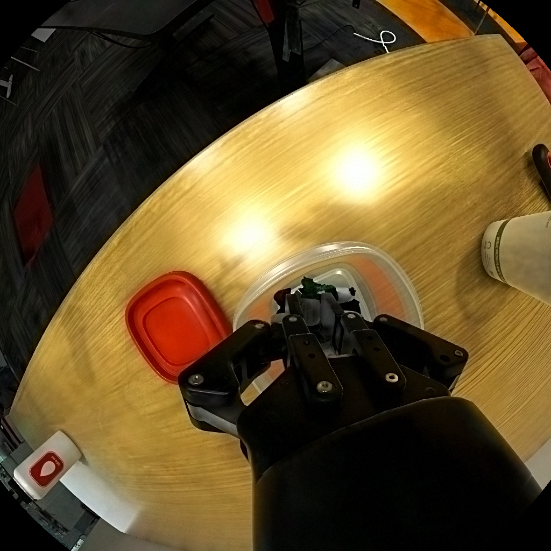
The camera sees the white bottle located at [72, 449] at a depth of 0.313 metres.
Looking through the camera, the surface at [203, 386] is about 0.075 metres away.
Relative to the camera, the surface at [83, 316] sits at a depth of 0.244 metres.
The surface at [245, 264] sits 0.207 metres from the camera.
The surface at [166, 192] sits 0.204 metres from the camera.
